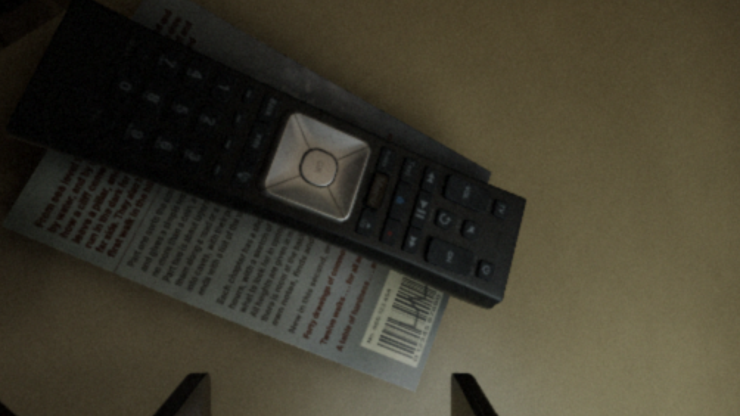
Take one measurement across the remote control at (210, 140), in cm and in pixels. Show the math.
Actual size ≈ 18.6 cm
Opposite edges: (40, 62), (508, 278)
Size in the image = √((508 - 40)² + (278 - 62)²) = 515 px
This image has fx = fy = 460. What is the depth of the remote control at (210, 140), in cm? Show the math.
Distance from the camera = focal length × actual size / size in the image = 460 × 18.6 / 515 = 16.6 cm
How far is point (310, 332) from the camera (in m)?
0.186
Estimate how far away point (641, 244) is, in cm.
29.6
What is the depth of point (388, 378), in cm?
19.6
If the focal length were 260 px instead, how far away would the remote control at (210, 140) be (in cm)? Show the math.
Distance from the camera = focal length × actual size / size in the image = 260 × 18.6 / 515 = 9.4 cm
